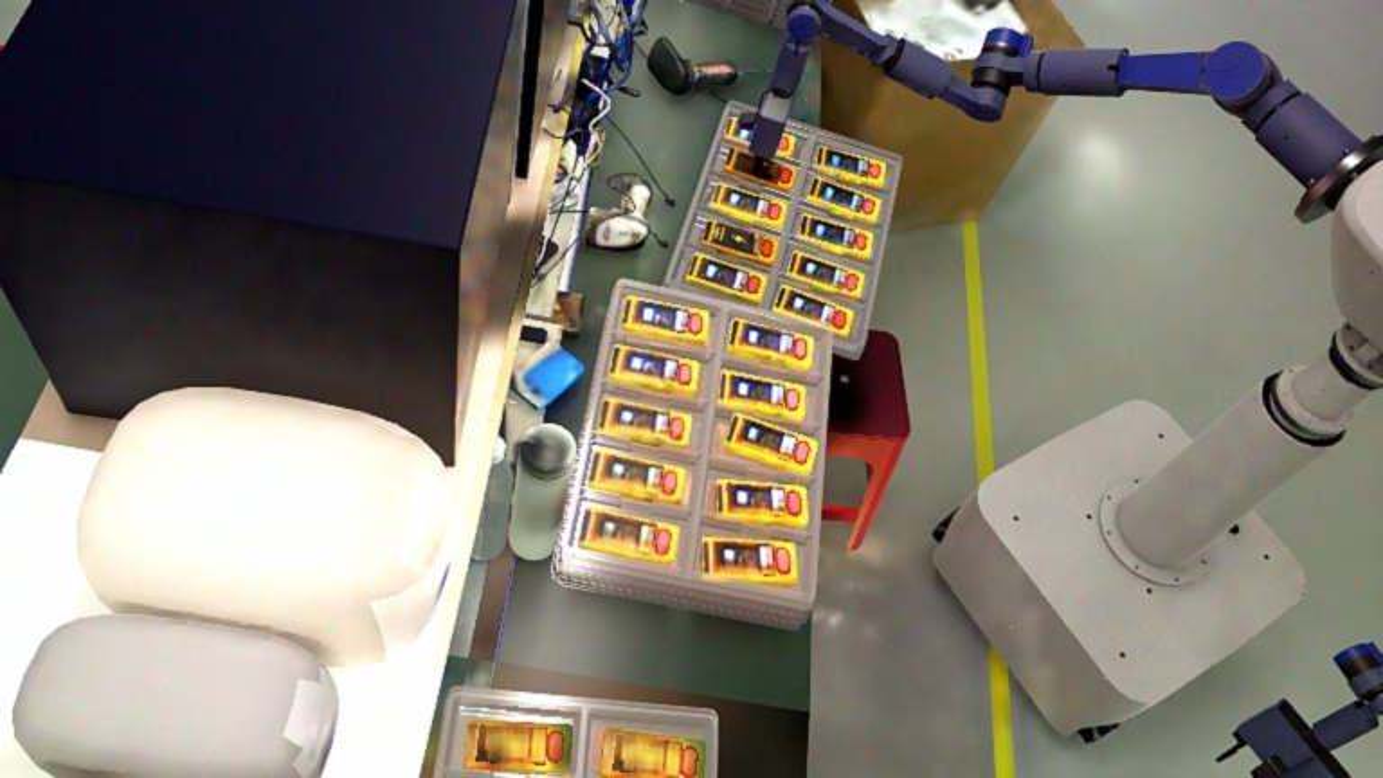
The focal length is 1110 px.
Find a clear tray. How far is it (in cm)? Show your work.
Position in the image: (683, 253)
Endpoints: (695, 193), (884, 256)
Size in pixels = √((884 − 695)² + (256 − 193)²) = 199 px
True size ≈ 34.4 cm
Depth = focal length × true size / size in pixels = 1110 × 34.4 / 199 = 191.9 cm
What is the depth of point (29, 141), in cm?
82.4
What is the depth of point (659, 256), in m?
1.871
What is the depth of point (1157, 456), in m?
2.466
